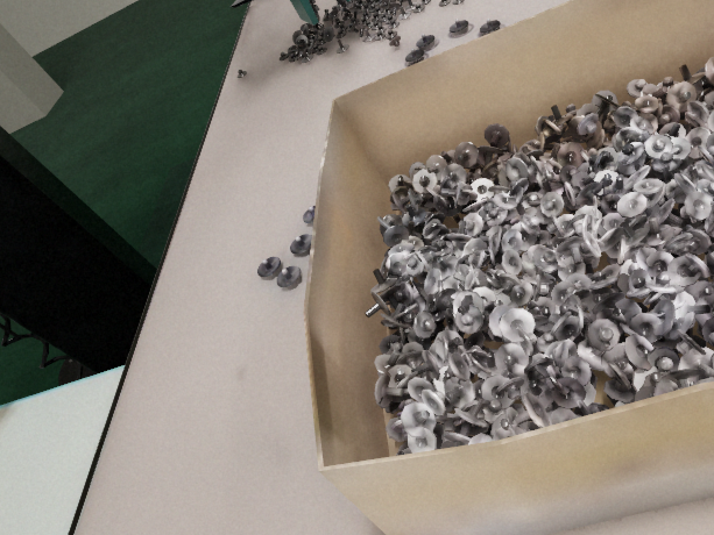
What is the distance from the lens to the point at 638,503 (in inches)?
4.27

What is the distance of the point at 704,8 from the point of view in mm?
175

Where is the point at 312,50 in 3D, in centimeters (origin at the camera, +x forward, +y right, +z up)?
(39.4, -2.9, 15.3)

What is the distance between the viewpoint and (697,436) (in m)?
0.09

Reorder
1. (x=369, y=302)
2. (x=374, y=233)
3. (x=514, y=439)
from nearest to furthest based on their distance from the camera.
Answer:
(x=514, y=439)
(x=369, y=302)
(x=374, y=233)

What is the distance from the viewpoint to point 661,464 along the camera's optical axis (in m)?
0.10

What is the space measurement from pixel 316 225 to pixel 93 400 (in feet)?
0.55

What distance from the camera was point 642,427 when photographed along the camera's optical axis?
9.0cm

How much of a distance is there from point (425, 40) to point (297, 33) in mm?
125

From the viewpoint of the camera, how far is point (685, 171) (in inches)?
6.07

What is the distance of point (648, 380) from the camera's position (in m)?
0.12

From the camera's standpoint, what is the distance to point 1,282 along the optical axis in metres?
0.63

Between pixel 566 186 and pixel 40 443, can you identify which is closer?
pixel 566 186

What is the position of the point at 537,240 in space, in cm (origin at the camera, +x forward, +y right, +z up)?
(16.9, 6.1, 0.8)

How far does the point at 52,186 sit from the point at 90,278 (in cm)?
11.7

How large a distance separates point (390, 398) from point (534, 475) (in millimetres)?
54

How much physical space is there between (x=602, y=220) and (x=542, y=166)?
36 millimetres

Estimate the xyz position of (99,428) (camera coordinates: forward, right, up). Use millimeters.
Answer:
(241, -115, -75)

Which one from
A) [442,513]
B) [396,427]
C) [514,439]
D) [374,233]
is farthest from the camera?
[374,233]

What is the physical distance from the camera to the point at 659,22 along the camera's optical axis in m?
0.18

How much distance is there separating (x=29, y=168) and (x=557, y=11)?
0.65 metres
